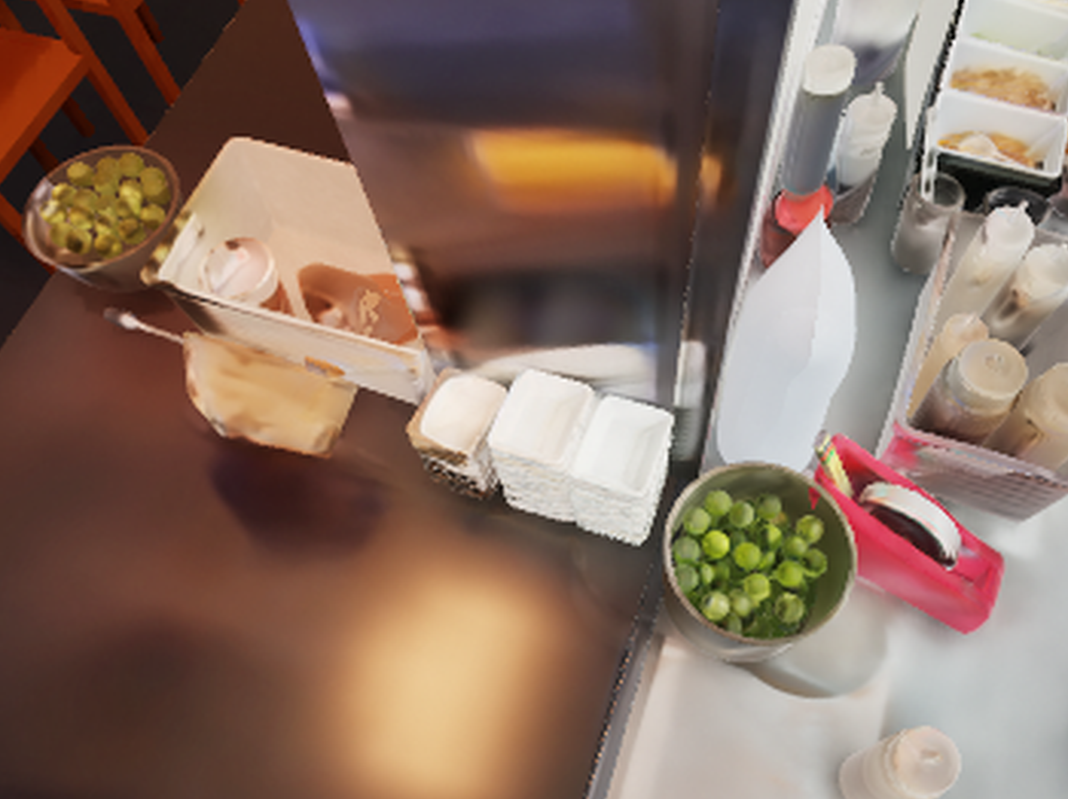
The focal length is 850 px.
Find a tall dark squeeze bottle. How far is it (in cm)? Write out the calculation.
Location: (810, 172)
Endpoints: (796, 194), (833, 46)
Apparent size = √((833 - 796)² + (194 - 46)²) = 153 px
True size ≈ 14.8 cm
Depth = focal length · true size / apparent size = 850 · 14.8 / 153 = 82.2 cm
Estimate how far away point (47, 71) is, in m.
1.72
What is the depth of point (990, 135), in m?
0.95
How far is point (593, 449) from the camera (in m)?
0.69
